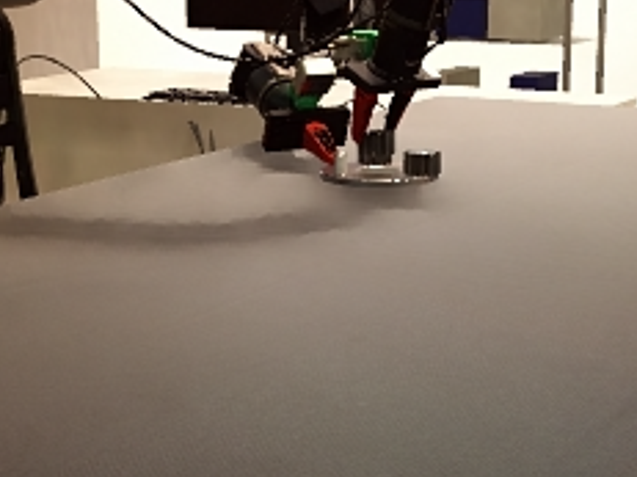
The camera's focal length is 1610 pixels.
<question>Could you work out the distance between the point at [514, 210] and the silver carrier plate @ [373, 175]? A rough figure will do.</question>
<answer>Approx. 0.2 meters</answer>
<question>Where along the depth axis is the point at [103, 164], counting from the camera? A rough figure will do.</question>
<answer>Approx. 3.3 meters</answer>
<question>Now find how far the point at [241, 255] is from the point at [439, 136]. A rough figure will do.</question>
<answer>Approx. 0.8 meters</answer>
